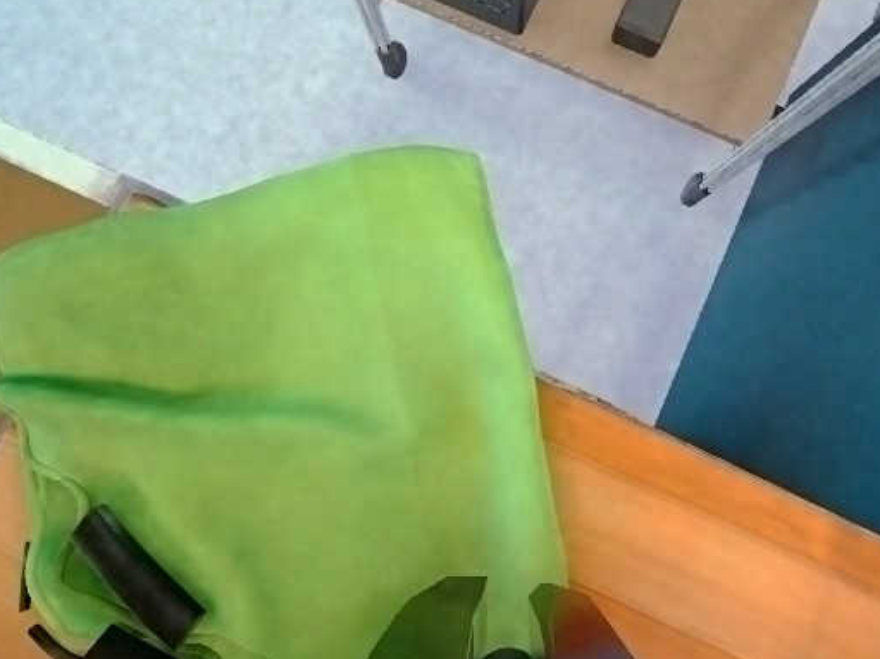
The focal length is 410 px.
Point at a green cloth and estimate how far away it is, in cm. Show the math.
Location: (350, 369)
Edges: (31, 526), (537, 398)
Apparent size = √((537 - 31)² + (526 - 398)²) = 522 px
True size ≈ 14.1 cm
Distance from the camera = focal length · true size / apparent size = 410 · 14.1 / 522 = 11.1 cm
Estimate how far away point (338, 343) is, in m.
0.109
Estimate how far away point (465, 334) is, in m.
0.110
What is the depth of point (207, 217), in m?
0.113
